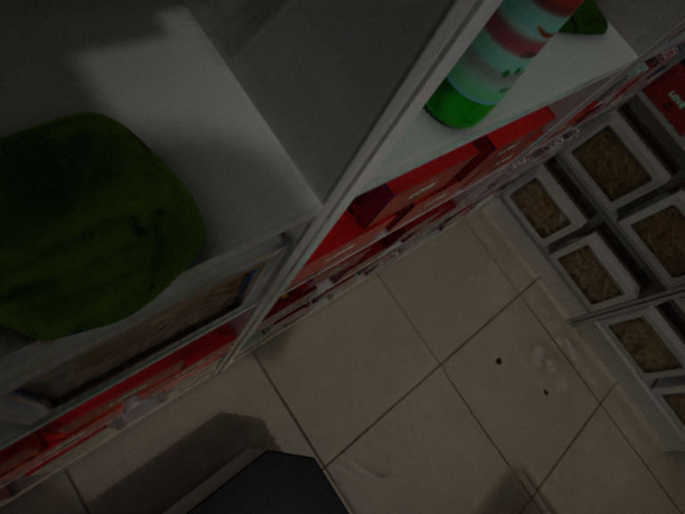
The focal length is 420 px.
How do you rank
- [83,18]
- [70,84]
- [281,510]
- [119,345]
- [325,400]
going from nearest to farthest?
[70,84] < [83,18] < [119,345] < [281,510] < [325,400]

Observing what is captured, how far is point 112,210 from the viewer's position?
0.630ft

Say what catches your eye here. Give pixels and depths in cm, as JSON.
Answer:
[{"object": "green cloth", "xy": [75, 252], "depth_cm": 18.0}, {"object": "window gift box", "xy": [194, 316], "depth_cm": 39.1}]

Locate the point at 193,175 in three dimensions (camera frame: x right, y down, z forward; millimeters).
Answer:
(-90, -49, 253)

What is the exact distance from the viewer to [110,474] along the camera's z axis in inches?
33.17

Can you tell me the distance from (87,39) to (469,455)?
1212 millimetres

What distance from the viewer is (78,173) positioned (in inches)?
7.59

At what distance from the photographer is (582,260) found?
1.316 metres

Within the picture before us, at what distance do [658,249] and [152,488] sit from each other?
136.9 centimetres

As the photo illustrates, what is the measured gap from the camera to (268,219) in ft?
0.851

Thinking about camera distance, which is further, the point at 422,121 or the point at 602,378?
the point at 602,378

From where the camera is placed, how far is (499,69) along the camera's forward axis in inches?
11.73

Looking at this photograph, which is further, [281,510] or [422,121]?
[281,510]

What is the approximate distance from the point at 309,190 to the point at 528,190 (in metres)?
1.254

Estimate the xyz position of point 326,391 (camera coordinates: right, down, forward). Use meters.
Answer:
(-0.040, 0.341, 1.063)

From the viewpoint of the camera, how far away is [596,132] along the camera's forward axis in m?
1.121

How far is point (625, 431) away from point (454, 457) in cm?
66.9

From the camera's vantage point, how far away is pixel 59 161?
192mm
